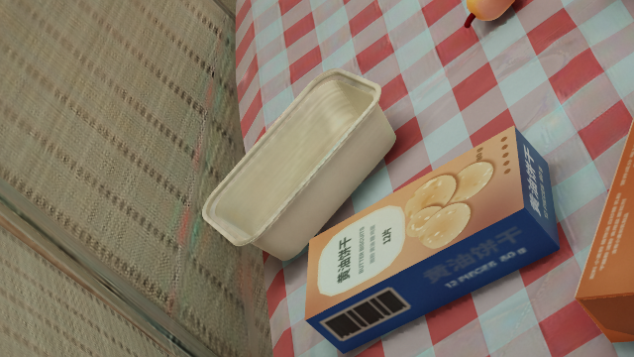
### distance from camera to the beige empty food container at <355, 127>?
105.4 cm

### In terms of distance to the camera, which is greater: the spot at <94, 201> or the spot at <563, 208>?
The spot at <94, 201>

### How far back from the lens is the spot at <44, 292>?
114.9 cm

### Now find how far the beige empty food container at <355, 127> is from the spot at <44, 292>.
32.9 cm

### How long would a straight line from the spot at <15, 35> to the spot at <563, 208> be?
66.9 cm

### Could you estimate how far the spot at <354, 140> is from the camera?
106.9 cm

